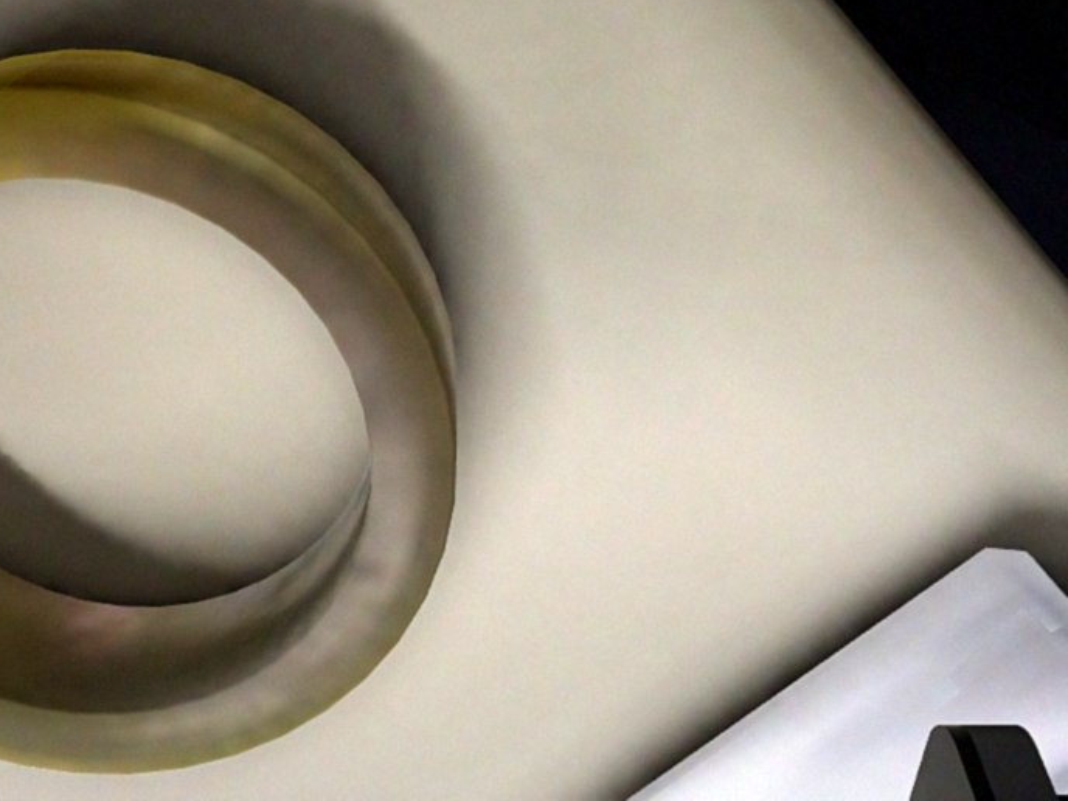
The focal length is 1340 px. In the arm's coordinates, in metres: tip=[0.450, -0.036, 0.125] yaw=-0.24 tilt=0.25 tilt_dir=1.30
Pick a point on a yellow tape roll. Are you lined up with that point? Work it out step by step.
Yellow tape roll: at (87, 110)
Spot straight below the gripper: (456, 433)
Error right in the image ≈ -0.039 m
Error up in the image ≈ 0.049 m
Image right, in the arm's axes = (cos(yaw), sin(yaw)) = (cos(-0.24), sin(-0.24)) = (0.971, -0.238)
Image up, in the arm's axes = (-sin(yaw), cos(yaw)) = (0.238, 0.971)
Move = error right × image right + error up × image up = -0.039 × (0.971, -0.238) + 0.049 × (0.238, 0.971) = (-0.026, 0.057) m
Target = tip + move = (0.450, -0.036) + (-0.026, 0.057) = (0.424, 0.021) m
Distance to move = √((-0.026)² + 0.057²) = 0.063 m
Lined up (within 0.02 m)? 0.063 ≥ 0.02, so no
